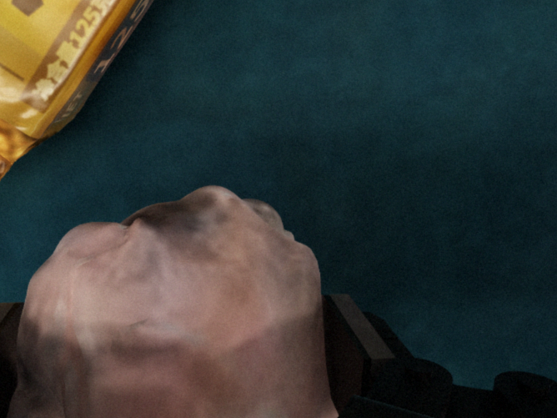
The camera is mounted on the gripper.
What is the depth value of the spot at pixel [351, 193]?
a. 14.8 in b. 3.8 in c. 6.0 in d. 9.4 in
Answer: d.
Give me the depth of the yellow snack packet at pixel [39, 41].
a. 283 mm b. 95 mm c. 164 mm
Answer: c.
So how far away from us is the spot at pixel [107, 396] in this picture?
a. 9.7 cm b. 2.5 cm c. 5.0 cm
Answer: a.
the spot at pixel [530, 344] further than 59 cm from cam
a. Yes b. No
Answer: b.
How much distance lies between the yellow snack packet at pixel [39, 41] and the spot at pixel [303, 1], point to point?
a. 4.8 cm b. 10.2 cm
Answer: b.
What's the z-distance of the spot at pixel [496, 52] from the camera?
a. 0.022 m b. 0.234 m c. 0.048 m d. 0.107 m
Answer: b.
